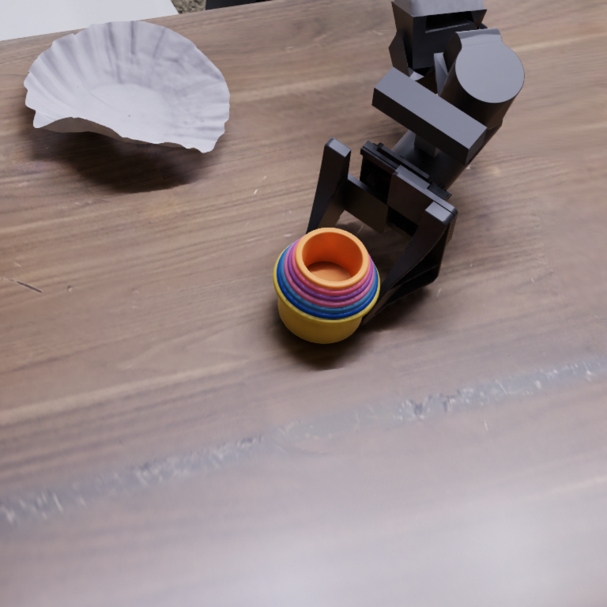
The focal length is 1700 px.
What's the range from the camera to the purple cup located at (316, 295)? Measure in cm. Don't use digits. Answer: One hundred thirty-three centimetres
Q: distance between the light blue cup located at (293, 293) and the point at (418, 41)? Measure in cm. Don't use digits. Answer: Twenty-five centimetres
What's the camera depth reading for the point at (279, 316)? Measure in cm. Don't use digits. Answer: One hundred forty centimetres
how far away is the point at (565, 391) from the camera in this shot
Measure in cm. Don't use digits. Answer: One hundred thirty-eight centimetres
Estimate the distance from the camera to the white coffee filter located at (157, 73). Measure in cm. Don't use digits. Answer: One hundred fifty-two centimetres
Tell me how far into the scene the orange cup located at (322, 254) sits, measured from the camera. Measure in cm. Don't use digits. Answer: One hundred thirty-eight centimetres
Depth reading at the pink cup located at (295, 267)? Measure in cm. Don't use digits. Answer: One hundred thirty-four centimetres
How far from the camera would you say the light blue cup located at (293, 293) is? Measure in cm. Don't use digits. Answer: One hundred thirty-four centimetres
